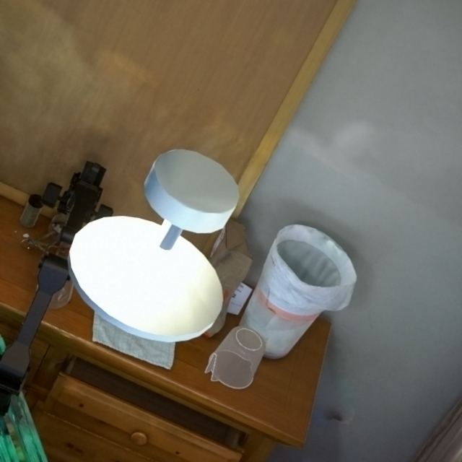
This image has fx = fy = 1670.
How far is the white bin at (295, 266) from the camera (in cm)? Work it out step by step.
True span ≈ 36.3 cm
Edge pixels: (275, 358), (326, 235)
Span in pixels = √((326 - 275)² + (358 - 235)²) = 133 px
Depth = focal length × true span / span in pixels = 1670 × 36.3 / 133 = 455.8 cm
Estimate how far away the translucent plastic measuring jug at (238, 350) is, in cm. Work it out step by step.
True span ≈ 16.1 cm
Edge pixels: (224, 384), (248, 327)
Span in pixels = √((248 - 224)² + (384 - 327)²) = 62 px
Depth = focal length × true span / span in pixels = 1670 × 16.1 / 62 = 433.7 cm
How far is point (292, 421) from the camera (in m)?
4.395
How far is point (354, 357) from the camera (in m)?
4.862
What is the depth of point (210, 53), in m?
4.233
